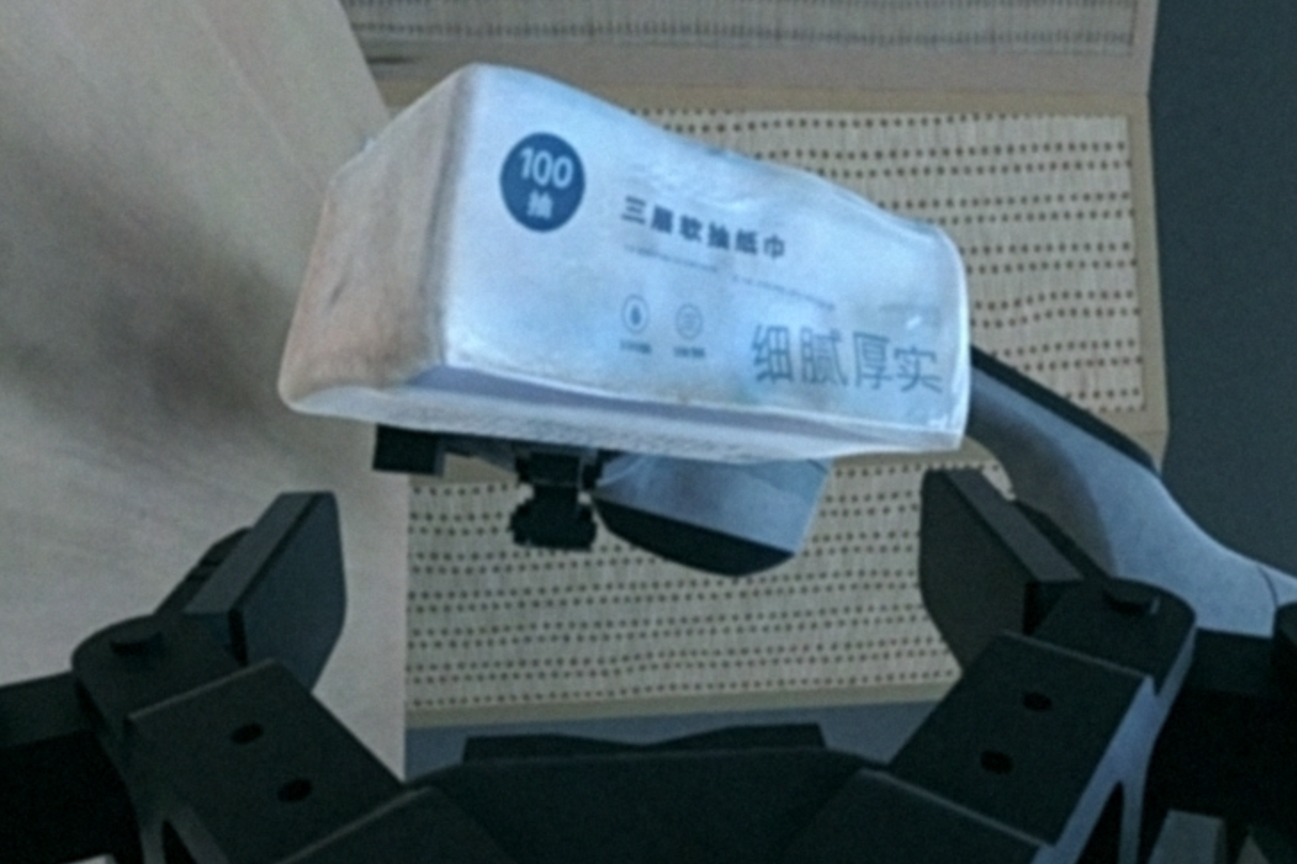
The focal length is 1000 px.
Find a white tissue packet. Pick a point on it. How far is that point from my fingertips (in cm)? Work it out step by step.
Where the fingertips would meet: at (631, 524), depth ≈ 15.3 cm
White tissue packet: at (611, 335), depth ≈ 20.0 cm
Ahead = object depth - fingertip depth = 20.0 - 15.3 = 4.7 cm
Right of the fingertips ≈ -0.4 cm
Down from the fingertips ≈ -2.8 cm
Straight-line distance = sqrt(ahead^2 + right^2 + down^2) = sqrt(4.7^2 + (-0.4)^2 + (-2.8)^2) = 5.5 cm
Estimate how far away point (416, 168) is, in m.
0.207
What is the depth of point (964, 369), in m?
0.254
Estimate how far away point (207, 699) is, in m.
0.082
